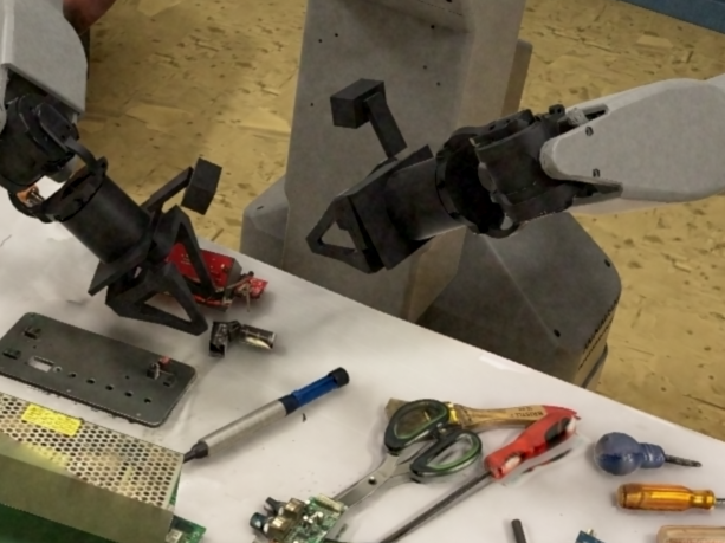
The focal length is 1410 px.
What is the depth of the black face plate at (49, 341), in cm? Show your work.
Physical size ≈ 17.3 cm
Edge pixels: (0, 338), (179, 399)
Apparent size = sqrt((179 - 0)^2 + (399 - 338)^2) = 189 px
Depth = focal length * physical size / apparent size = 1410 * 17.3 / 189 = 129.1 cm
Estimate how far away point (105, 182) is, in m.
1.177
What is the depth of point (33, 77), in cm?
117.4
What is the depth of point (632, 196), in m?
1.000
